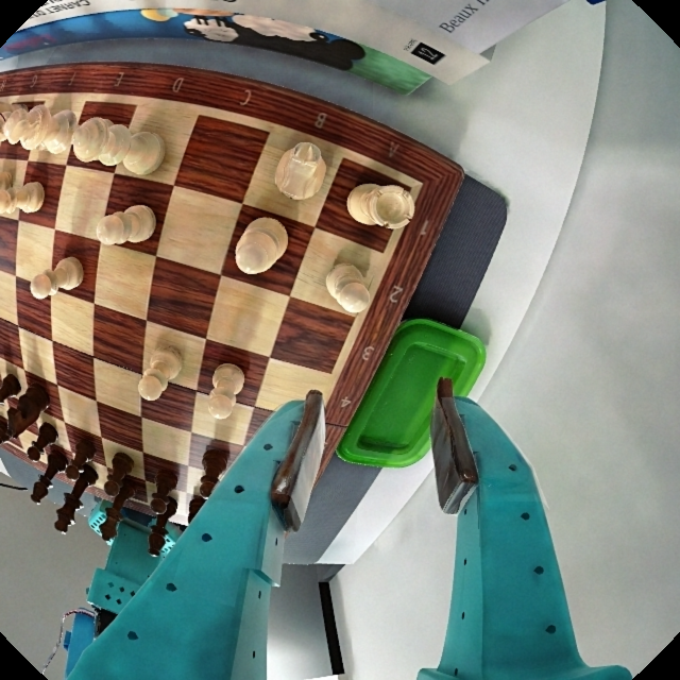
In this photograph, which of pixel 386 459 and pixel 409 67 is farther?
pixel 386 459

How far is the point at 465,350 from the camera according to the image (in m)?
0.176

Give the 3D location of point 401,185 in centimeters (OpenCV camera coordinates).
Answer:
(2.5, -6.3, 11.3)

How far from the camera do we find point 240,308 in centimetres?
12.6

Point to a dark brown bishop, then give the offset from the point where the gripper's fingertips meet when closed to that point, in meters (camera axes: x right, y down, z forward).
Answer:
(38, 489), offset (-0.210, 0.084, 0.044)

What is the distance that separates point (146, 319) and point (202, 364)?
0.113 ft

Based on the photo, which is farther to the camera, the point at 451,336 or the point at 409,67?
the point at 451,336

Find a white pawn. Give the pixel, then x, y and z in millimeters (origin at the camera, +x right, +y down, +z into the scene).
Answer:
[356, 293], at (5, -15, 101)

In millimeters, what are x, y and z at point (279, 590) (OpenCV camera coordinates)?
(-141, 589, 550)

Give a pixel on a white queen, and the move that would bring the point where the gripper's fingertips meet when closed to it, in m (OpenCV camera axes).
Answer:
(141, 146), offset (-0.084, -0.084, 0.008)

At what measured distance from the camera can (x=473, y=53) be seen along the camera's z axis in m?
0.063

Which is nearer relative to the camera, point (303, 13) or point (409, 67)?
point (303, 13)

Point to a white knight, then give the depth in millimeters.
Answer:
(305, 172), 78 millimeters

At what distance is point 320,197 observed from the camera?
4.37 inches

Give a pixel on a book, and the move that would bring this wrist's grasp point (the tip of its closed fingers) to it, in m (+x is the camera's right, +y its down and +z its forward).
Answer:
[347,53], offset (-0.009, -0.134, 0.019)

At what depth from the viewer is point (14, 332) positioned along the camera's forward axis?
4.22 inches

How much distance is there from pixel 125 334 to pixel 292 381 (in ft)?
0.280

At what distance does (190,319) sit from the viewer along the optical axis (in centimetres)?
12.5

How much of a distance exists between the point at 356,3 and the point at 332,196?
75 millimetres

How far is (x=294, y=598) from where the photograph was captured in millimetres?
453

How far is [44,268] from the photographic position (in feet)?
0.325

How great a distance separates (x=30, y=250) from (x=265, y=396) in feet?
0.486
